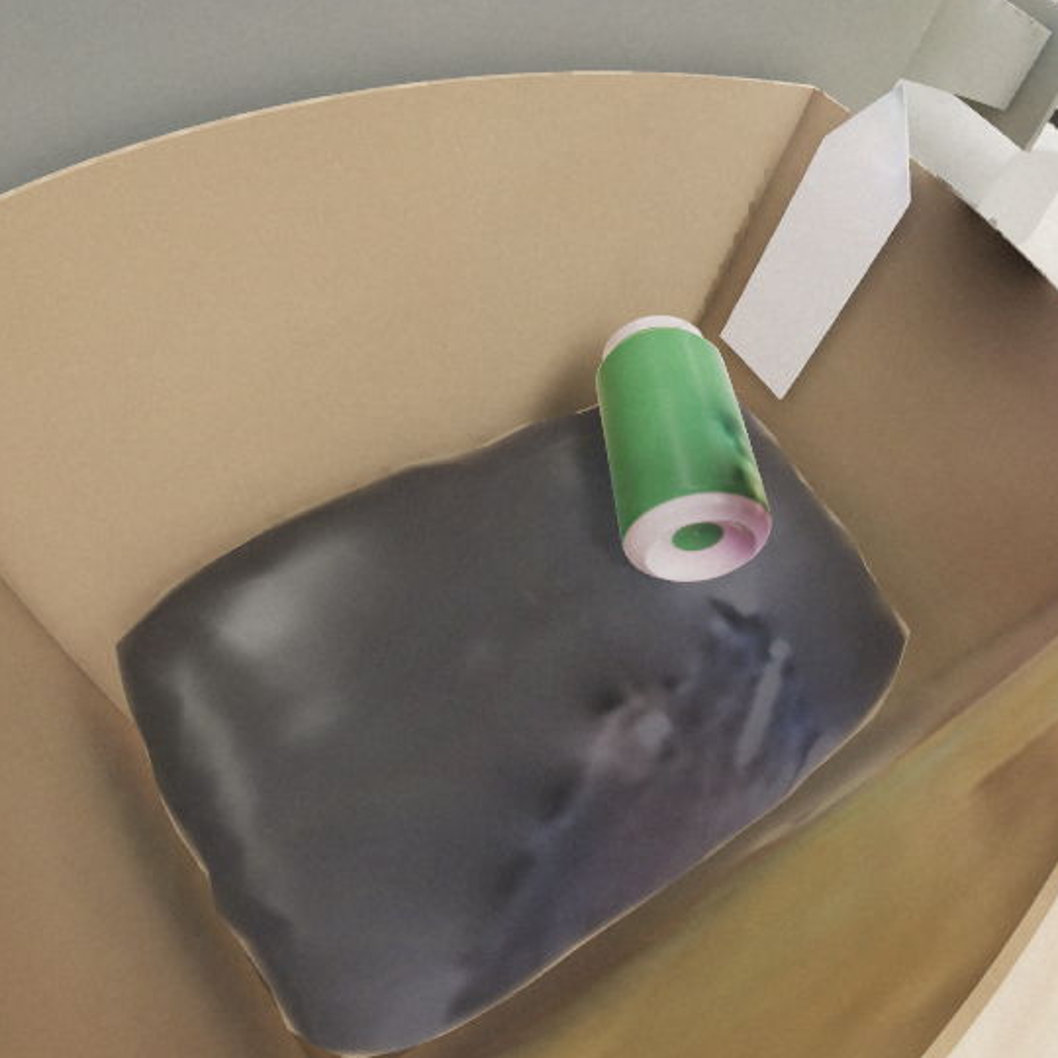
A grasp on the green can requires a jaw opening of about 61 millimeters.
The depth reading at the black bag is 266 millimeters.
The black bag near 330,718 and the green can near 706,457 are 180 millimeters apart.
